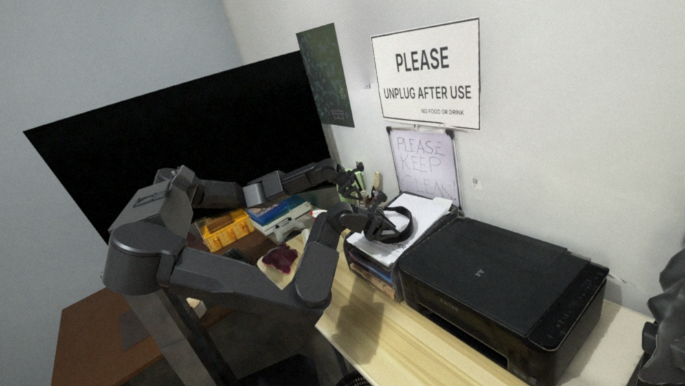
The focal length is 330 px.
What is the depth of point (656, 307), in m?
0.537
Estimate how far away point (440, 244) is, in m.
1.005
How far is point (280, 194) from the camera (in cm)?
128.1
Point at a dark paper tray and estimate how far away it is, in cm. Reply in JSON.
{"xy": [454, 208], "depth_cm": 113.5}
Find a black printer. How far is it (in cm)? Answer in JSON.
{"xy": [499, 285], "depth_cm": 81.1}
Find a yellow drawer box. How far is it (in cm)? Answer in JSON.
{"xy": [209, 230], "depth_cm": 171.2}
